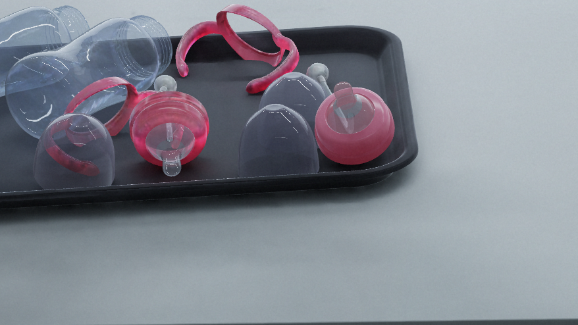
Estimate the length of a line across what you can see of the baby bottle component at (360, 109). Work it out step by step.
Real size ~ 5.4 cm
Edge pixels: (315, 116), (387, 106)
Size in the image = sqrt((387 - 315)**2 + (116 - 106)**2) = 73 px
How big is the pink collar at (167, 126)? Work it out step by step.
Real size ~ 5.9 cm
Edge pixels: (140, 102), (199, 154)
Size in the image = sqrt((199 - 140)**2 + (154 - 102)**2) = 79 px
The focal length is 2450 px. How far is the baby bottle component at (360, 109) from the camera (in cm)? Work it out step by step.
Distance from the camera = focal length * real size / size in the image = 2450 * 5.4 / 73 = 181.2 cm
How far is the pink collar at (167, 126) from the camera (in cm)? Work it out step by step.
Distance from the camera = focal length * real size / size in the image = 2450 * 5.9 / 79 = 183.0 cm
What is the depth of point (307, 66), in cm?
201.3
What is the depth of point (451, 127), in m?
1.883
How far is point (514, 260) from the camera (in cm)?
166.2
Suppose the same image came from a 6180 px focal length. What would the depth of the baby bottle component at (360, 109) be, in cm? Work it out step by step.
Distance from the camera = focal length * real size / size in the image = 6180 * 5.4 / 73 = 457.2 cm
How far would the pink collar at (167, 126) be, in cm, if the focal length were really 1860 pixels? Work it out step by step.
Distance from the camera = focal length * real size / size in the image = 1860 * 5.9 / 79 = 138.9 cm
